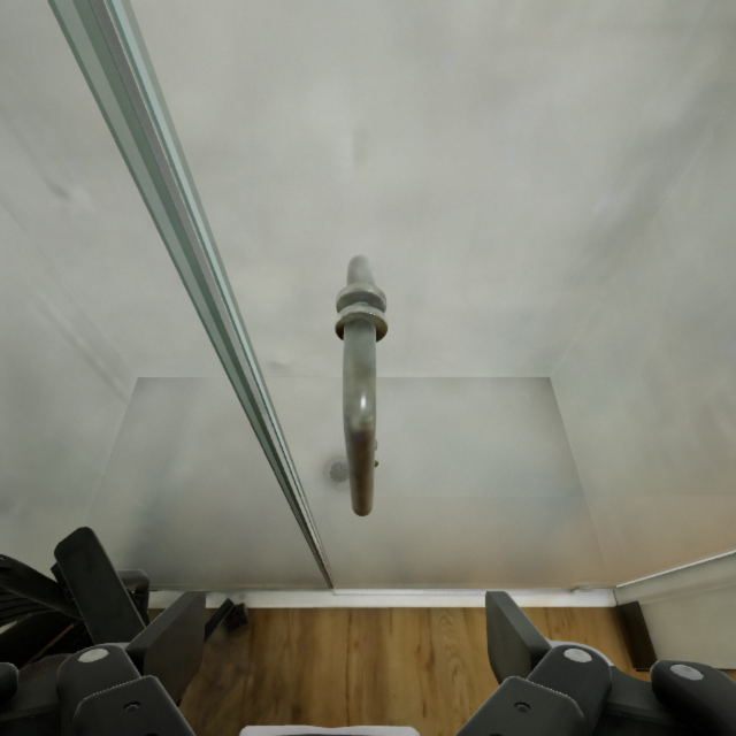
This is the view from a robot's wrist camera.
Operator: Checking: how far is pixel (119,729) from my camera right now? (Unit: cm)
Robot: 6.1 cm
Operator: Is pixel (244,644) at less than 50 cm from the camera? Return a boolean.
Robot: false
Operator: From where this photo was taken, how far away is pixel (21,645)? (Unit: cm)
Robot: 71.3 cm
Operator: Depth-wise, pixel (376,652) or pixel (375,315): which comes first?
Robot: pixel (375,315)
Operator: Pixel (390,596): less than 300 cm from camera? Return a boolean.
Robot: true
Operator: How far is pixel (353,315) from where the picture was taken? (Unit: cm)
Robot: 23.6 cm
